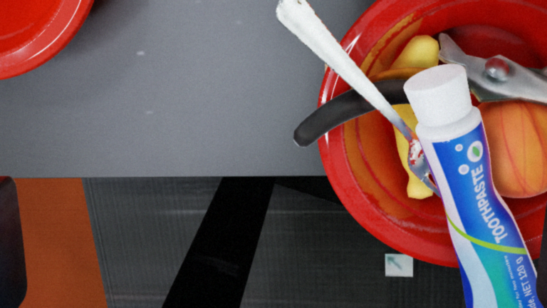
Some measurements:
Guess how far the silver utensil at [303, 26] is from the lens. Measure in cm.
~30.1cm.
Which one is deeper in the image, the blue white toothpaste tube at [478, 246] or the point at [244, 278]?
The point at [244, 278].
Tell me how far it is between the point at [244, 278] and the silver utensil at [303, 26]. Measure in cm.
~52.2cm.
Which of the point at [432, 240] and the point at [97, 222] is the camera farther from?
The point at [97, 222].
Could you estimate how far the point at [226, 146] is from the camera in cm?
~42.6cm.
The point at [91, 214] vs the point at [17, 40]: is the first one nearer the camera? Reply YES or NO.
NO.
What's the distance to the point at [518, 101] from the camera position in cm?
~34.6cm.
